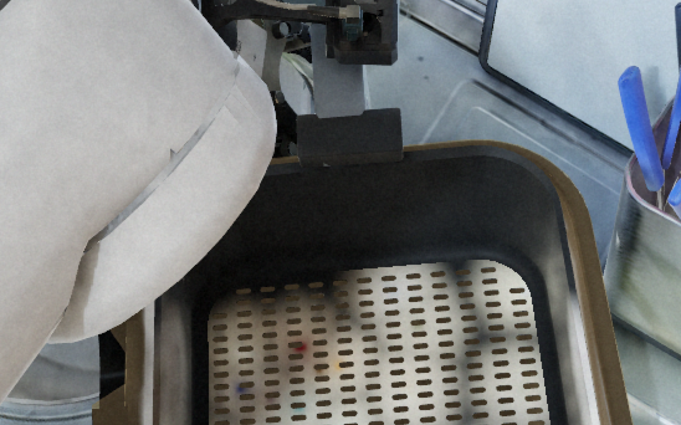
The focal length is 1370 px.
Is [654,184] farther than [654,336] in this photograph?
No

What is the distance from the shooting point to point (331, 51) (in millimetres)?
714

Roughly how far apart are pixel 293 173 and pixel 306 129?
0.03 m

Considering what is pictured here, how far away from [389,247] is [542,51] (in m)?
0.16

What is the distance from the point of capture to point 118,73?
0.33 meters

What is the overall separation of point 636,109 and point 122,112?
0.40 m

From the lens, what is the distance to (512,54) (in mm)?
864

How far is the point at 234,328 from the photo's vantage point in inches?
31.44

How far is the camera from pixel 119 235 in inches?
13.39

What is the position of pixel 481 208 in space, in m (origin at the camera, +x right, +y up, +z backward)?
(0.079, 0.003, -0.775)

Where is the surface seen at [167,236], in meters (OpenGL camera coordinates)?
(-0.044, -0.006, -0.343)

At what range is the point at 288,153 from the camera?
2.608 feet

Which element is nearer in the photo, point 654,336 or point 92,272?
point 92,272

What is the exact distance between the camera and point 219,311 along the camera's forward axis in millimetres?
805

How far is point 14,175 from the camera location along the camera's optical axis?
312mm

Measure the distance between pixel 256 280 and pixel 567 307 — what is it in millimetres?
199

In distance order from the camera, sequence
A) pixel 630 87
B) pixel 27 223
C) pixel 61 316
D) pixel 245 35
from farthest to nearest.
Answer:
1. pixel 245 35
2. pixel 630 87
3. pixel 61 316
4. pixel 27 223

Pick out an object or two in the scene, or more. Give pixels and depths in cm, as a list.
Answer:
- air fryer basket (277,240): 79.4 cm
- blue utensil (633,106): 67.7 cm
